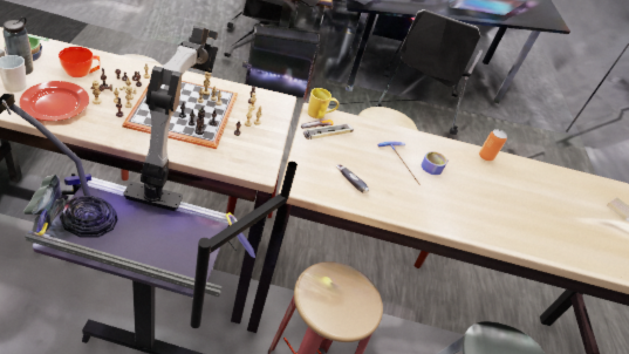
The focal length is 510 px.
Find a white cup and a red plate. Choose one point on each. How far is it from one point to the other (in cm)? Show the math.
White cup: pixel (14, 65), depth ≈ 202.2 cm
Red plate: pixel (59, 108), depth ≈ 197.2 cm
Gap across the image ≈ 26.6 cm
Depth gap = 202.2 - 197.2 = 5.0 cm
Distance = √(gap across the image² + depth gap²) = √(26.6² + 5.0²) = 27.1 cm
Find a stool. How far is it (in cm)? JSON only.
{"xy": [483, 345], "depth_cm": 189.6}
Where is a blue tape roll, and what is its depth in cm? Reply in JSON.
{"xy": [439, 162], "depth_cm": 203.2}
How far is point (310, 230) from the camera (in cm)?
301.8
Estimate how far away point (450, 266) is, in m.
2.963
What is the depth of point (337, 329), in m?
1.790
